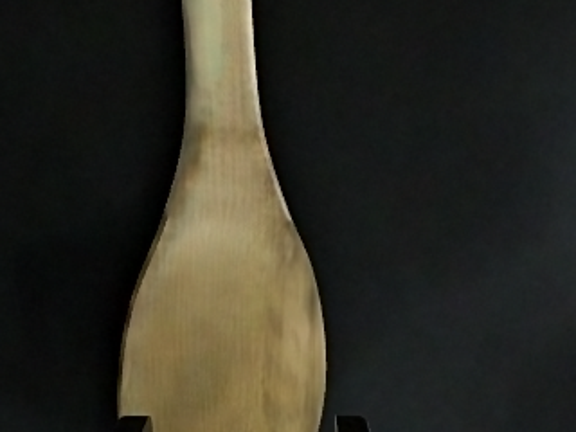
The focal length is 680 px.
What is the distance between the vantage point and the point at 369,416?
232mm

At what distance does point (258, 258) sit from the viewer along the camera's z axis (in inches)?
7.67

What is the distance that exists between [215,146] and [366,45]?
0.198ft

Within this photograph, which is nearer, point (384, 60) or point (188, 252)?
point (188, 252)

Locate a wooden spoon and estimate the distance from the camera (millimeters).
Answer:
(260, 353), 201 millimeters

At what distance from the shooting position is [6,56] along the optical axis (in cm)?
16.3

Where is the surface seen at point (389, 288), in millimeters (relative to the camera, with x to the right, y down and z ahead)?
(34, 24, 226)

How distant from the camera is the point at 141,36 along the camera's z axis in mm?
177

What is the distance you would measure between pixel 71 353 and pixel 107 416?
0.072 feet

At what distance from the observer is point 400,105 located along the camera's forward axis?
216 mm

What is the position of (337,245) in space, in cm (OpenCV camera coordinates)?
(1.5, 0.9, 21.4)

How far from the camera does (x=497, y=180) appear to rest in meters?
0.240

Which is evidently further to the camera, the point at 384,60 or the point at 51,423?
the point at 384,60

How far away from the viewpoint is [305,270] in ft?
0.656

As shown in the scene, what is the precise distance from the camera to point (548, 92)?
0.243 m

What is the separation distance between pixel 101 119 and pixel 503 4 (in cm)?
13.7

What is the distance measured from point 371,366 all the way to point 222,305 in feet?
0.208

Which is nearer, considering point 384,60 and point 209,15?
point 209,15
